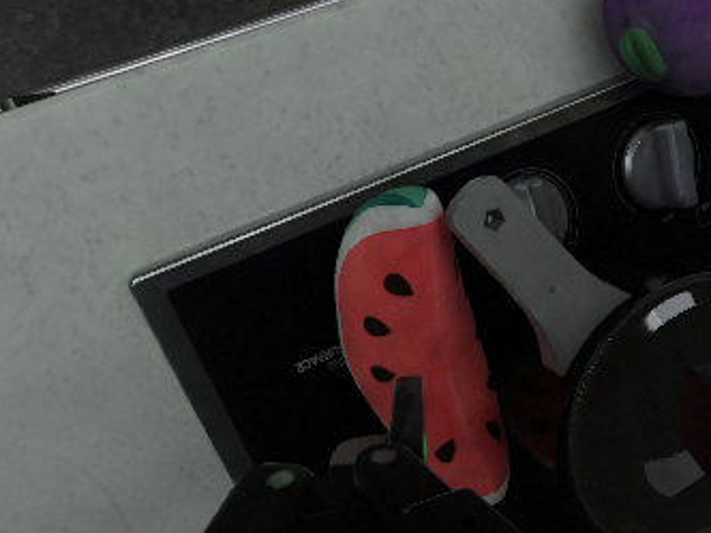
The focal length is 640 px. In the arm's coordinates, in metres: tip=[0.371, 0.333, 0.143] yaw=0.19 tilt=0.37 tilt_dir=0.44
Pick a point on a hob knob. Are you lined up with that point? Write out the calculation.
Hob knob: at (649, 170)
Spot straight below the gripper: (448, 333)
Gap right in the image ≈ 0.125 m
Gap up in the image ≈ 0.053 m
Image right, in the arm's axes = (cos(yaw), sin(yaw)) = (cos(0.19), sin(0.19)) = (0.982, 0.189)
Image up, in the arm's axes = (-sin(yaw), cos(yaw)) = (-0.189, 0.982)
Move = gap right * image right + gap up * image up = 0.125 * (0.982, 0.189) + 0.053 * (-0.189, 0.982) = (0.113, 0.076) m
New position = tip + move = (0.371, 0.333) + (0.113, 0.076) = (0.484, 0.409) m
Length of the move = sqrt(0.113^2 + 0.076^2) = 0.136 m
Lined up (within 0.02 m)? 0.136 >= 0.02, so no
